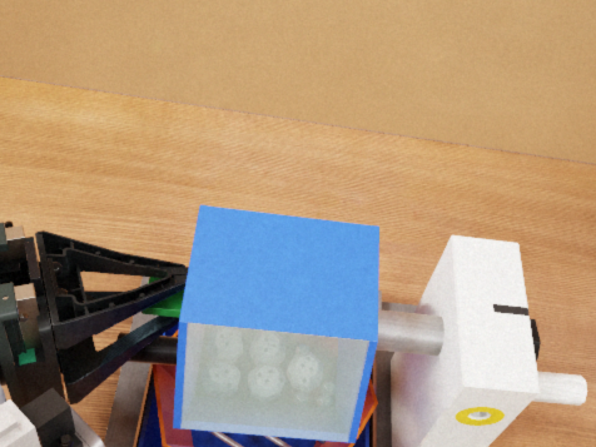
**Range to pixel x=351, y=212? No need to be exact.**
About 62 cm.

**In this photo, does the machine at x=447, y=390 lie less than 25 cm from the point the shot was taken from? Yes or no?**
No.

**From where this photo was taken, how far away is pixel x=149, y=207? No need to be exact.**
About 60 cm.

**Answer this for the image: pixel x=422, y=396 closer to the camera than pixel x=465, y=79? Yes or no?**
Yes.

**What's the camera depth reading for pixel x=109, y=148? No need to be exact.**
About 63 cm.

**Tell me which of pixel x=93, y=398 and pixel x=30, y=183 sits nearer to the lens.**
Pixel x=93, y=398.

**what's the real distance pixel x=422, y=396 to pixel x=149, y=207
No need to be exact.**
About 30 cm.

